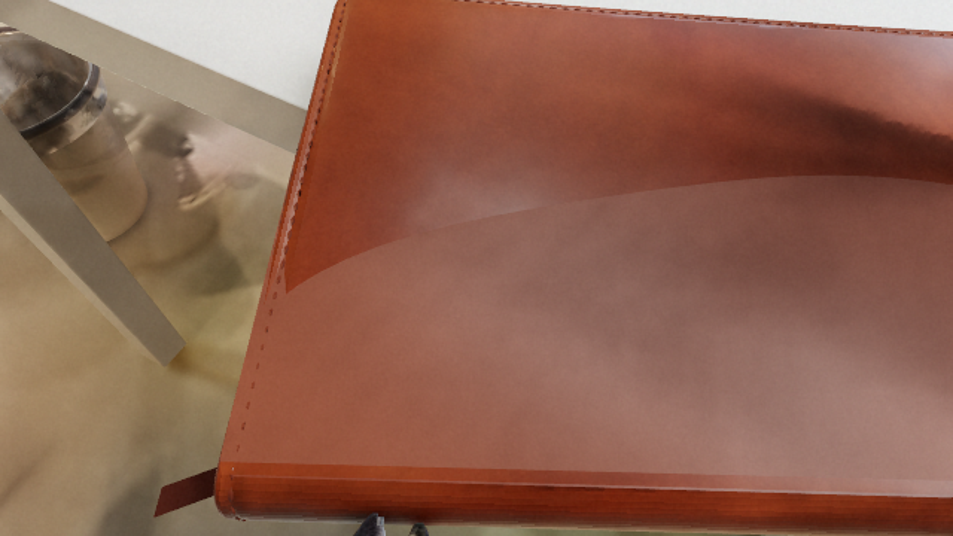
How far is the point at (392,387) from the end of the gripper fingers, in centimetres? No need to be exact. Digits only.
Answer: 3
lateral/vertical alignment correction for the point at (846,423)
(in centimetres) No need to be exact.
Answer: 8 to the right, 1 up
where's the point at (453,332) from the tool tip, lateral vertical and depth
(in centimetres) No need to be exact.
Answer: 1 to the right, 3 up, 3 forward
